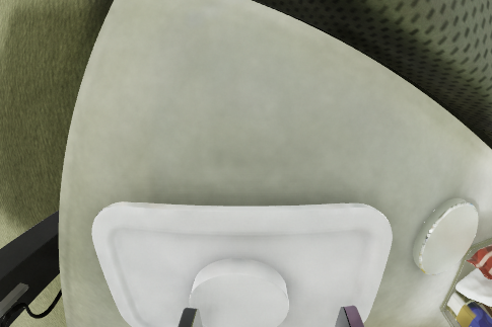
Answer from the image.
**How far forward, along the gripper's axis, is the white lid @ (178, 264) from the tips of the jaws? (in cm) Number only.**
1.6

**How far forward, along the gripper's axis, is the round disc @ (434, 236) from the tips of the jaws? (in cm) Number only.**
3.8

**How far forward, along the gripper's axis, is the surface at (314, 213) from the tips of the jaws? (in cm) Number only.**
1.5

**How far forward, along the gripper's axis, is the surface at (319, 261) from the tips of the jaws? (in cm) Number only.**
1.8

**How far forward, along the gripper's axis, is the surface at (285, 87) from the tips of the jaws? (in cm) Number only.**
4.7

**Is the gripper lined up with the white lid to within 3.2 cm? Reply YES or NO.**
NO.

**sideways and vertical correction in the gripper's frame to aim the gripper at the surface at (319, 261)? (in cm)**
right by 2.5, then up by 2.0

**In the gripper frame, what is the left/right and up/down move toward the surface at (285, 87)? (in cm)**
right by 0.8, then up by 10.6

